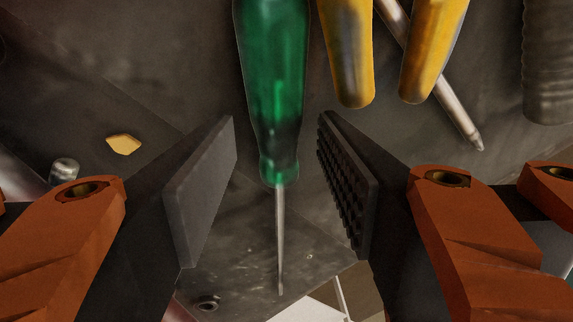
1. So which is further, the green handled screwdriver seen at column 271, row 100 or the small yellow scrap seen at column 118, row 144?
The small yellow scrap is the more distant one.
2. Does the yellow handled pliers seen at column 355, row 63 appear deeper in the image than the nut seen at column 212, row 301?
no
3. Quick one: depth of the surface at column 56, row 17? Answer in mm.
About 94 mm.
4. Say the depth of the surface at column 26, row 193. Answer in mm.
The depth is 115 mm.
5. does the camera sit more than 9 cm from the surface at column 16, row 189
yes
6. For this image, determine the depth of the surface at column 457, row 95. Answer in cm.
About 12.9 cm from the camera.
